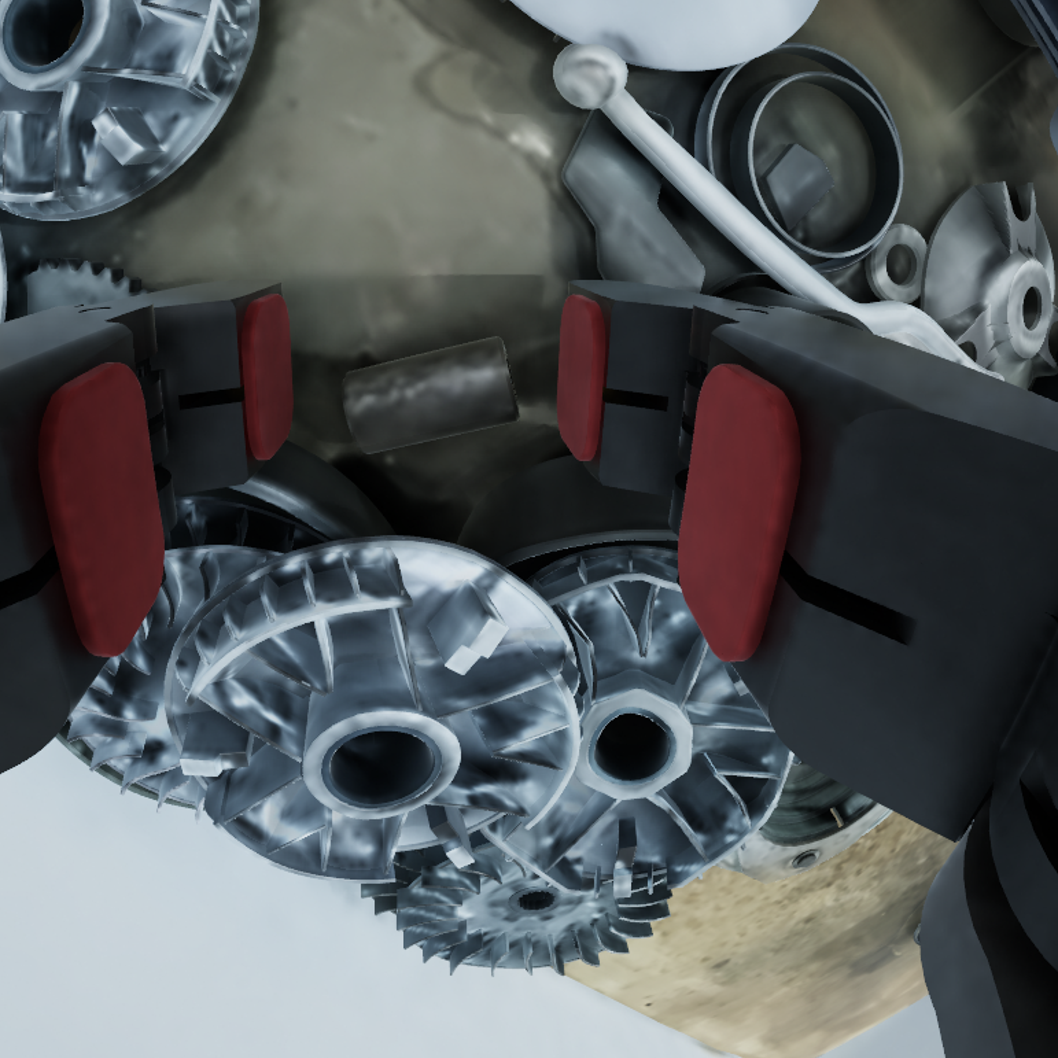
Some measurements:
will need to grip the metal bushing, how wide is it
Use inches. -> 0.9 in
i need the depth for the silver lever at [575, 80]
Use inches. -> 5.7 in
